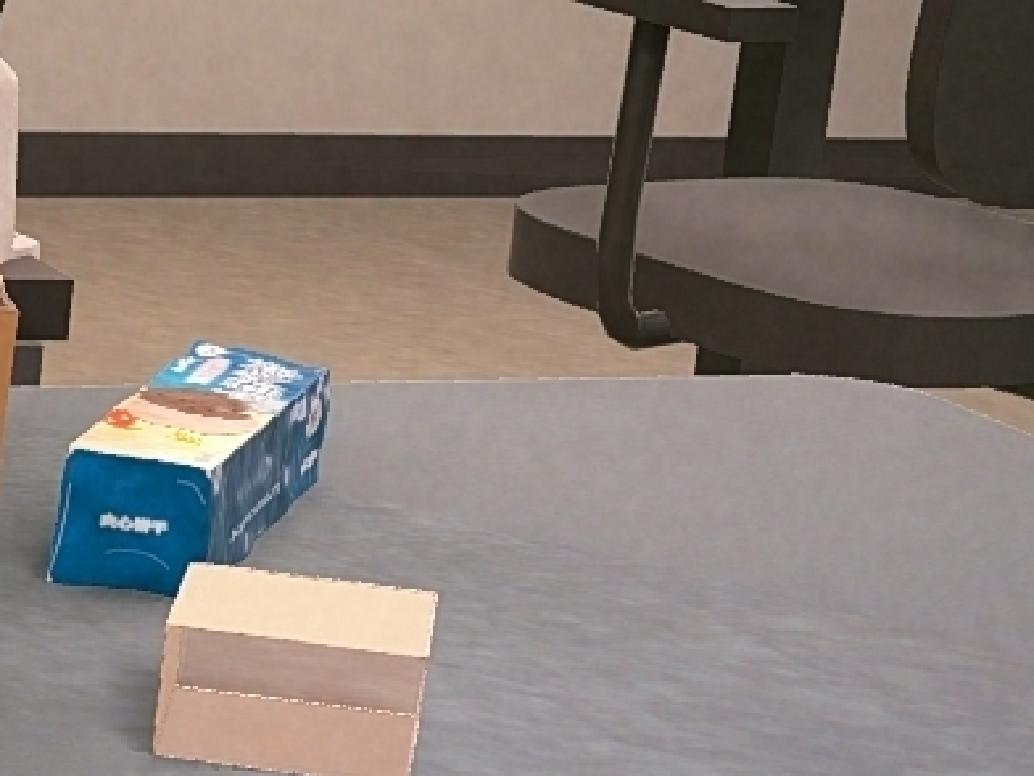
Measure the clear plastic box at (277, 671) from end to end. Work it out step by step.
True span: about 8.1 cm
Opposite edges: (163, 656), (423, 691)
Apparent span = sqrt((423 - 163)^2 + (691 - 656)^2) = 262 px
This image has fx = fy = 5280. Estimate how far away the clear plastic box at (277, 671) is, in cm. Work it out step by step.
Distance = focal length * true span / apparent span = 5280 * 8.1 / 262 = 163.2 cm
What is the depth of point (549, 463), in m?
2.095
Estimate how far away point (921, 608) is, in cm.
193.7
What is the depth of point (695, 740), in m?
1.734
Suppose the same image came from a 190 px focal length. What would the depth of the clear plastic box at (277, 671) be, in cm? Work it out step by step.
Distance = focal length * true span / apparent span = 190 * 8.1 / 262 = 5.9 cm
